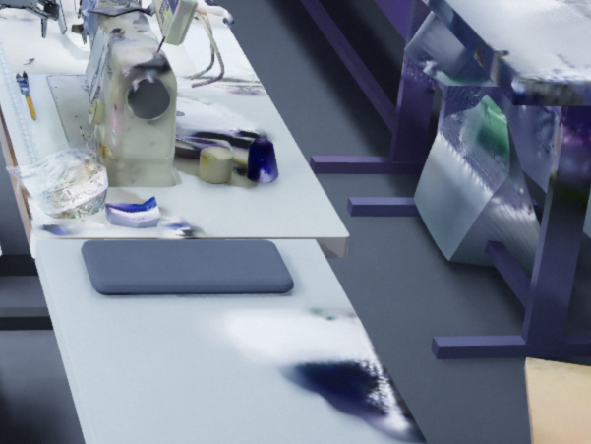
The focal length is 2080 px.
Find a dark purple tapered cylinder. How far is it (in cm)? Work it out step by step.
Location: (261, 153)
Opposite edges: (263, 138), (263, 183)
Apparent size = 183 - 138 = 45 px
True size ~ 8.1 cm
Depth = focal length * true size / apparent size = 2080 * 8.1 / 45 = 374.4 cm
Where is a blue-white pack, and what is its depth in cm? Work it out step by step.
Location: (132, 213)
Opposite edges: (106, 218), (159, 211)
Apparent size = sqrt((159 - 106)**2 + (218 - 211)**2) = 53 px
True size ~ 9.0 cm
Depth = focal length * true size / apparent size = 2080 * 9.0 / 53 = 353.2 cm
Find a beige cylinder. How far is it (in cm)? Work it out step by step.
Location: (209, 164)
Opposite edges: (214, 183), (217, 146)
Apparent size = sqrt((217 - 214)**2 + (183 - 146)**2) = 37 px
True size ~ 7.0 cm
Depth = focal length * true size / apparent size = 2080 * 7.0 / 37 = 393.5 cm
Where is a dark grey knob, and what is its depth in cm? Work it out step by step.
Location: (144, 100)
Opposite edges: (125, 97), (170, 97)
Apparent size = 170 - 125 = 45 px
True size ~ 7.7 cm
Depth = focal length * true size / apparent size = 2080 * 7.7 / 45 = 355.9 cm
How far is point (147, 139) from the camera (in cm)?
363.1
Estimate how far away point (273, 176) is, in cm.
376.8
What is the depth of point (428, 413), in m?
4.583
